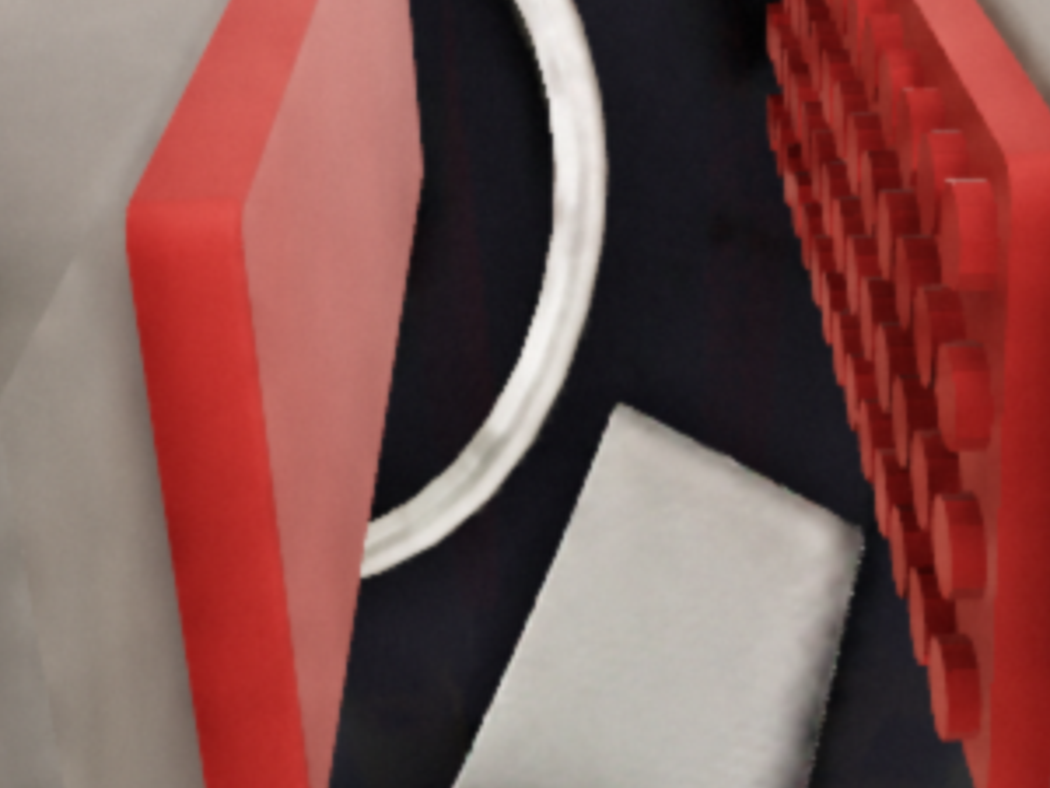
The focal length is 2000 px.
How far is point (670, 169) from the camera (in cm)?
12.1
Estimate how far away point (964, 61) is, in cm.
6.0
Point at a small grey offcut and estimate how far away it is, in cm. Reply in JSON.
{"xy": [621, 765], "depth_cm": 11.4}
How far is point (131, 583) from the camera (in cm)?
5.1
